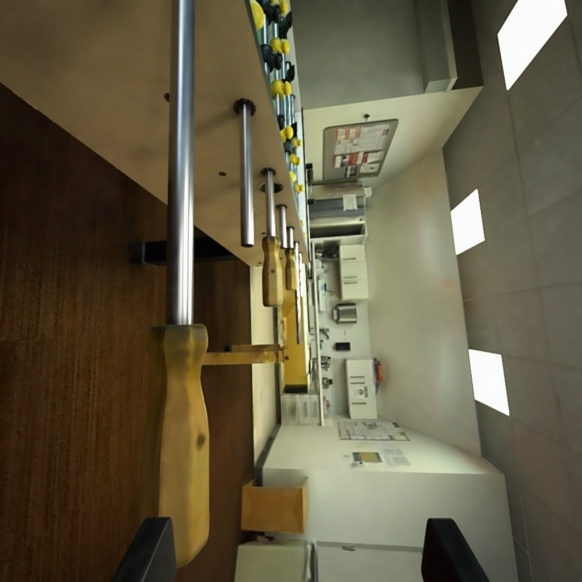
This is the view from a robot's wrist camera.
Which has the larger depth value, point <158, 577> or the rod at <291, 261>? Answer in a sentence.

Between point <158, 577> and the rod at <291, 261>, the greater distance from the camera belongs to the rod at <291, 261>.

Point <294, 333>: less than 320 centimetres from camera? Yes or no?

yes

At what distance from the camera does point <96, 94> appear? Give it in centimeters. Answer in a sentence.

Point <96, 94> is at a depth of 31.1 centimetres.

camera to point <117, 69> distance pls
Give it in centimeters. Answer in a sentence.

Measured from the camera, point <117, 69> is 28.2 centimetres away.

